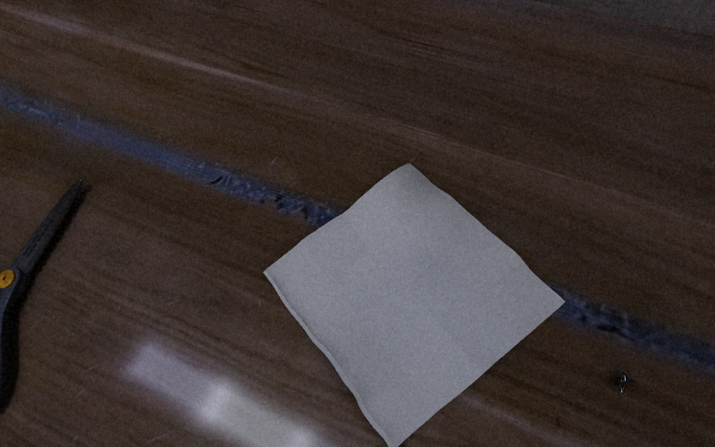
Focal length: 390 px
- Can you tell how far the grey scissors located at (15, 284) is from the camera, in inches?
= 11.7
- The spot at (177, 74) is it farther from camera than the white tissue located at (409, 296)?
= yes
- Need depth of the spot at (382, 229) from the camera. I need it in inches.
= 11.2
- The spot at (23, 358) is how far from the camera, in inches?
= 11.2
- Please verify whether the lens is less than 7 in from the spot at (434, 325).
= no
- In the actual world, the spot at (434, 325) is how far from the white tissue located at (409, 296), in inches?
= 1.0
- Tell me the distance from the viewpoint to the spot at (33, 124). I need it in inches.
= 14.6
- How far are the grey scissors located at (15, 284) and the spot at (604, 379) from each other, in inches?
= 16.6
